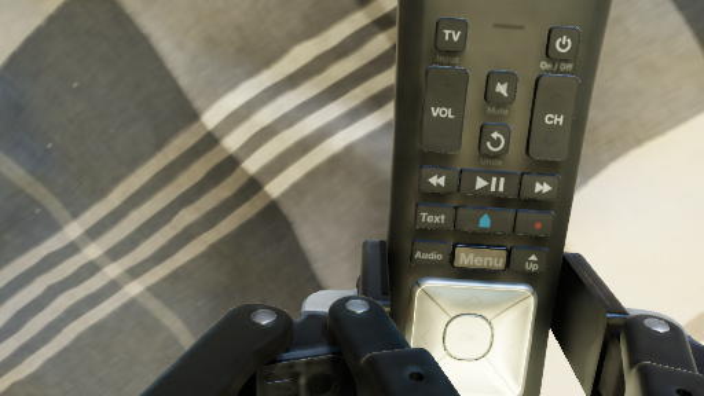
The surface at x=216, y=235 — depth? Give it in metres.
The camera is 0.25m from the surface at x=216, y=235.
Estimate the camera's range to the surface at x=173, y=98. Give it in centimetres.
I'd estimate 23cm.
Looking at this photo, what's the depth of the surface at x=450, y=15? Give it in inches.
Its depth is about 6in.
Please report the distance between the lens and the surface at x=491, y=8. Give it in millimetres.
142mm from the camera.
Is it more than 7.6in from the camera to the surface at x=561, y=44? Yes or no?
no
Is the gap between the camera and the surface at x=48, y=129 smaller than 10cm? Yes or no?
no
